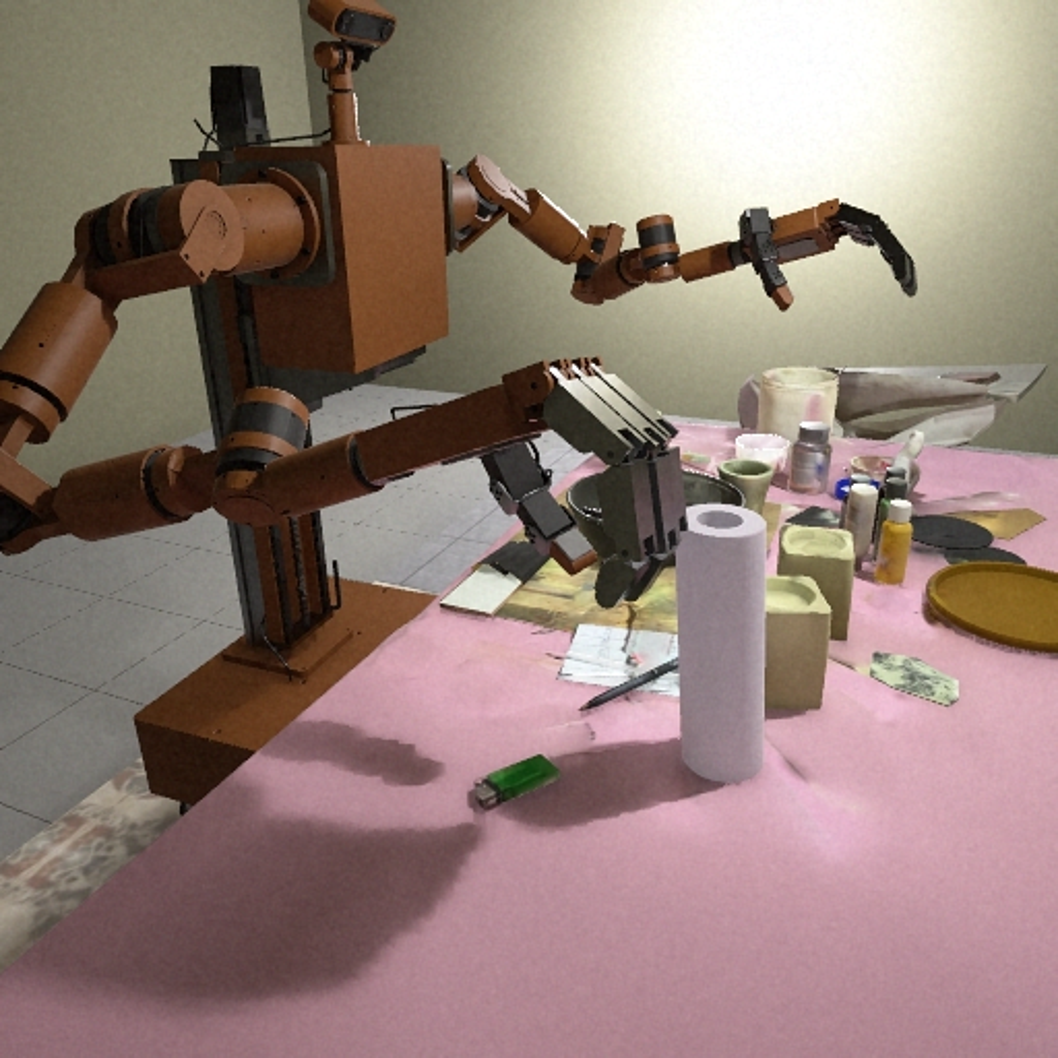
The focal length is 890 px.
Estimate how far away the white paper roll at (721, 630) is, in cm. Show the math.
Real span ≈ 22.9 cm
Opposite edges: (721, 504), (721, 780)
Span in the image = 780 - 504 = 276 px
Depth = focal length · real span / span in the image = 890 · 22.9 / 276 = 73.8 cm
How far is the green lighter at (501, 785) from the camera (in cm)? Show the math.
Real span ≈ 7.2 cm
Opposite edges: (475, 798), (551, 763)
Span in the image = √((551 - 475)² + (798 - 763)²) = 84 px
Depth = focal length · real span / span in the image = 890 · 7.2 / 84 = 76.3 cm
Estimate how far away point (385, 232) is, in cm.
126.9
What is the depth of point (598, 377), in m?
0.636
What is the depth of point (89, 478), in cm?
80.5
